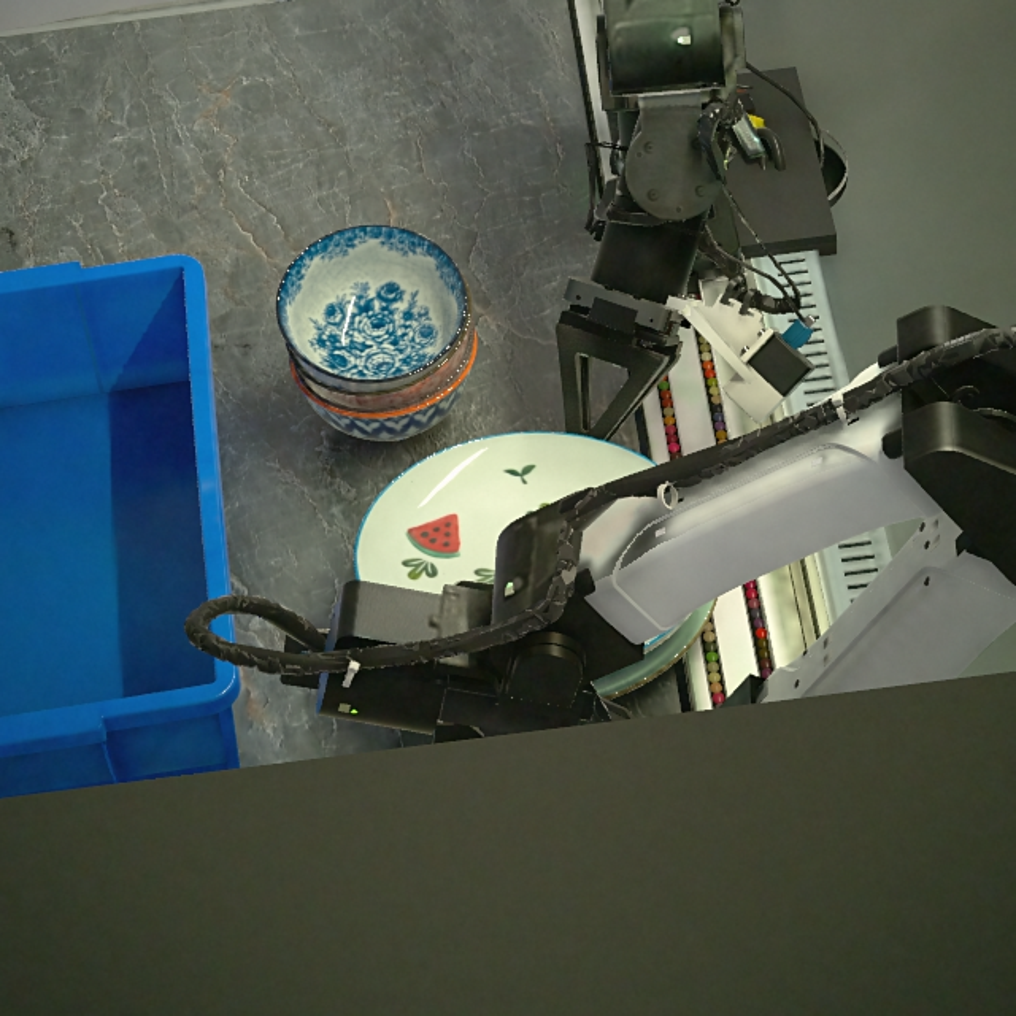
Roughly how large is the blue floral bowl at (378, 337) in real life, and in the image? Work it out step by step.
Actual size ≈ 11.5 cm
Opposite edges: (290, 347), (455, 265)
Size in the image = sqrt((455 - 290)^2 + (347 - 265)^2) = 184 px
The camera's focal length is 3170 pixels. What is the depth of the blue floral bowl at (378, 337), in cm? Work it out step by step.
Depth = focal length * actual size / size in the image = 3170 * 11.5 / 184 = 198.1 cm
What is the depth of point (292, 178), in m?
2.17
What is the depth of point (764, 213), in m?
2.09
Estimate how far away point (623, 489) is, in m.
1.47
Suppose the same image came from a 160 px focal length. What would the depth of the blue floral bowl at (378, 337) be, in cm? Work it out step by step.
Depth = focal length * actual size / size in the image = 160 * 11.5 / 184 = 10.0 cm
